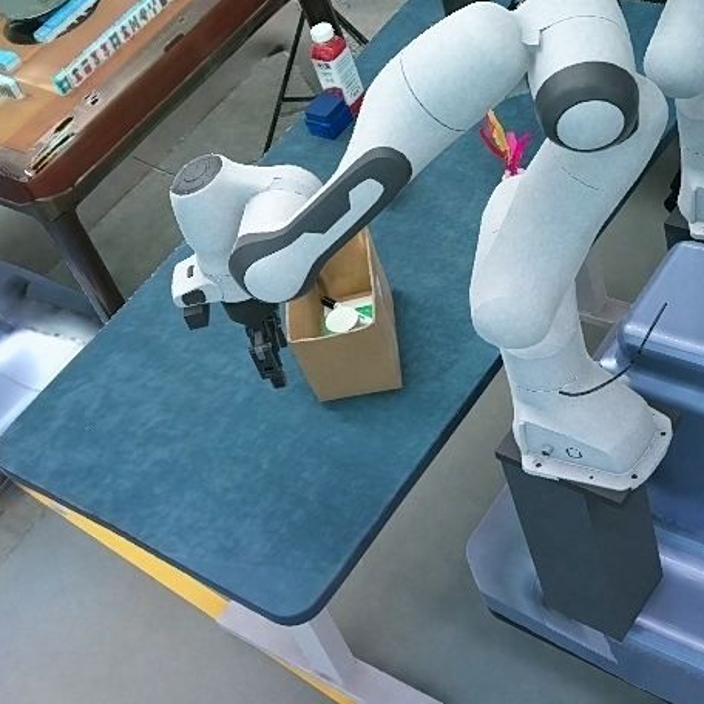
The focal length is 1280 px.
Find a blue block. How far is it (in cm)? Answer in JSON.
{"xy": [329, 115], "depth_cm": 243.4}
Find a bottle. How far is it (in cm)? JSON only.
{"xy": [334, 62], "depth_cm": 241.0}
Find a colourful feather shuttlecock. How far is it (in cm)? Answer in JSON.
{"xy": [511, 145], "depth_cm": 221.7}
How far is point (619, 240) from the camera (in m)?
3.132
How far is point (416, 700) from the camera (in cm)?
242.0
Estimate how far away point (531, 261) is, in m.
1.497
